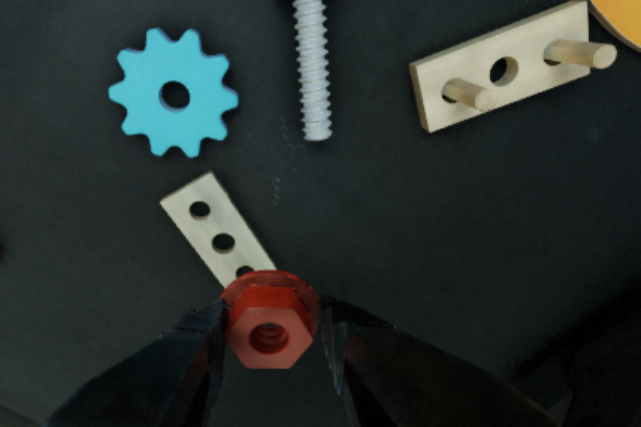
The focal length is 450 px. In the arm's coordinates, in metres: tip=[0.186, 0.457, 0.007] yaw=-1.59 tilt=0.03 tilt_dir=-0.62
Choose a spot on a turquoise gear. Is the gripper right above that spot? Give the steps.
Turquoise gear: at (148, 121)
Spot straight below the gripper: (262, 201)
Gap right in the picture ≈ -0.050 m
Gap up in the picture ≈ 0.043 m
Picture right, in the arm's axes = (cos(yaw), sin(yaw)) = (cos(-1.59), sin(-1.59)) = (-0.019, -1.000)
Picture up, in the arm's axes = (-sin(yaw), cos(yaw)) = (1.000, -0.019)
Move = gap right * picture right + gap up * picture up = -0.050 * (-0.019, -1.000) + 0.043 * (1.000, -0.019) = (0.044, 0.049) m
Goal = tip + move = (0.186, 0.457) + (0.044, 0.049) = (0.230, 0.506) m
Length of the move = sqrt(0.044^2 + 0.049^2) = 0.066 m
Lined up (within 0.02 m)? 0.066 >= 0.02, so no
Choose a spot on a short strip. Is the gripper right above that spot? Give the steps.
Short strip: at (235, 257)
Spot straight below the gripper: (262, 201)
Gap right in the picture ≈ -0.014 m
Gap up in the picture ≈ -0.028 m
Picture right, in the arm's axes = (cos(yaw), sin(yaw)) = (cos(-1.59), sin(-1.59)) = (-0.019, -1.000)
Picture up, in the arm's axes = (-sin(yaw), cos(yaw)) = (1.000, -0.019)
Move = gap right * picture right + gap up * picture up = -0.014 * (-0.019, -1.000) + (-0.028) * (1.000, -0.019) = (-0.028, 0.015) m
Goal = tip + move = (0.186, 0.457) + (-0.028, 0.015) = (0.158, 0.472) m
Length of the move = sqrt((-0.028)^2 + 0.015^2) = 0.032 m
Lined up (within 0.02 m)? 0.032 >= 0.02, so no
